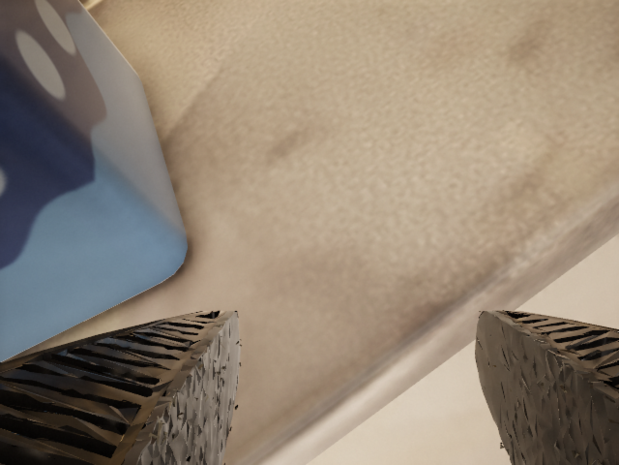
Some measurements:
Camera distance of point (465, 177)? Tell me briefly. 14.5 cm, roughly.
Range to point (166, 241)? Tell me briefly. Maybe 14.8 cm.
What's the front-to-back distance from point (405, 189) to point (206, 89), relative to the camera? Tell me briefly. Roughly 3.5 cm.
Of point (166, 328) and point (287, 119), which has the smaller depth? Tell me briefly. Point (166, 328), by the look of it.
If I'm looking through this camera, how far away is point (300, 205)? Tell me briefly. Approximately 15.6 cm.
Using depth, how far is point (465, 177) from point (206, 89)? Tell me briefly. Estimated: 8.0 cm.
